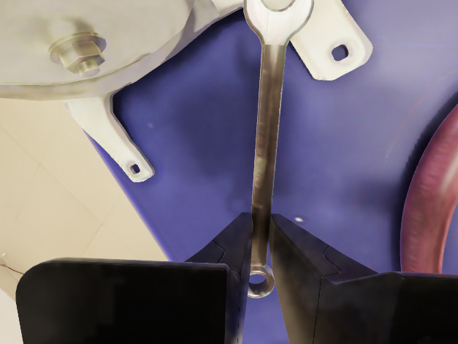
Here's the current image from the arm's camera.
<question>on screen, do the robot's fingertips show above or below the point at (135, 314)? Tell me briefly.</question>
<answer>The robot's fingertips appear above the point at (135, 314) in the image.</answer>
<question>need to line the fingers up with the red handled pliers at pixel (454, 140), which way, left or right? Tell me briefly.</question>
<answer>Right, judging by the image.</answer>
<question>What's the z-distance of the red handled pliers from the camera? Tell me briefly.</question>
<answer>Maybe 0.109 metres.</answer>
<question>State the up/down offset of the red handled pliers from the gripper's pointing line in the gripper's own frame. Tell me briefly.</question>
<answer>Just 0.035 metres up.</answer>
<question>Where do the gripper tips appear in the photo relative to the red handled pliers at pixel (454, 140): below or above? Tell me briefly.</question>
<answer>In the photo, the gripper tips are below the red handled pliers at pixel (454, 140).</answer>
